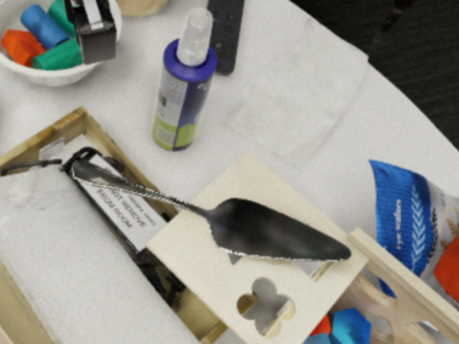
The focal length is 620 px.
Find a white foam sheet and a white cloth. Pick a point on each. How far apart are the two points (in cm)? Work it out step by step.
White foam sheet: at (73, 276), depth ≈ 51.5 cm
White cloth: at (264, 111), depth ≈ 72.0 cm
Offset in the image plane ≈ 23.6 cm
Depth offset = 72.0 - 51.5 = 20.5 cm
Distance = √(offset in the image plane² + depth offset²) = √(23.6² + 20.5²) = 31.3 cm
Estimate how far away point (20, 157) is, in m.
0.609
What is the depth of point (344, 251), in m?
0.472
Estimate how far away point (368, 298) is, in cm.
52.9
